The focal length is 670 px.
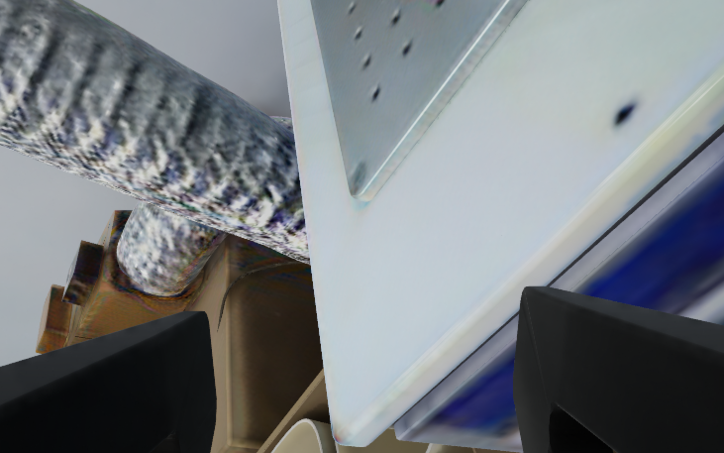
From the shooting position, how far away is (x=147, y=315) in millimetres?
941

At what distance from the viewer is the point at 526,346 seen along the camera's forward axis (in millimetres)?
72

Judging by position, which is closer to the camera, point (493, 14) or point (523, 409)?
point (523, 409)

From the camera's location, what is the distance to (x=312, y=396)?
0.492 metres

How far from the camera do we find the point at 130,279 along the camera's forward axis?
2.896 ft

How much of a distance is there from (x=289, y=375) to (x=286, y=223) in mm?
241

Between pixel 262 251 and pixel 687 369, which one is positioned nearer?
pixel 687 369

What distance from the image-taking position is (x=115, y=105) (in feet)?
1.583

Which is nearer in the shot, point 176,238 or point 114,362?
point 114,362

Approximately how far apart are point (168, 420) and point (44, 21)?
46.3 centimetres

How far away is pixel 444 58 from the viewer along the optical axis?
25.0cm

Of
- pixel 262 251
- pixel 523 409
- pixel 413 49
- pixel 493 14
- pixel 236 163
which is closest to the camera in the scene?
pixel 523 409

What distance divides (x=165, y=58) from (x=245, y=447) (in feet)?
1.326

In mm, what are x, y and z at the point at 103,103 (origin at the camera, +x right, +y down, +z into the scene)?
(-185, -88, 477)

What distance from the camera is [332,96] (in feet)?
1.096

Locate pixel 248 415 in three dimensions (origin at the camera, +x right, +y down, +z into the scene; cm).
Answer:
(-12.3, 20.4, 72.1)

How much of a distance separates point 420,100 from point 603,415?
21.7 centimetres

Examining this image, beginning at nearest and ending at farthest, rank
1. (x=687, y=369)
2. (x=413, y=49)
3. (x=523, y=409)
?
(x=687, y=369), (x=523, y=409), (x=413, y=49)

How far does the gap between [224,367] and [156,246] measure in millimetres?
185

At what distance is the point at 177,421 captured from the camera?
63mm

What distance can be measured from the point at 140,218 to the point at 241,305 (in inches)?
6.66

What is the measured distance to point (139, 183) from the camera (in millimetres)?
533

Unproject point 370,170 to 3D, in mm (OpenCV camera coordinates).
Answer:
(4, -23, 278)
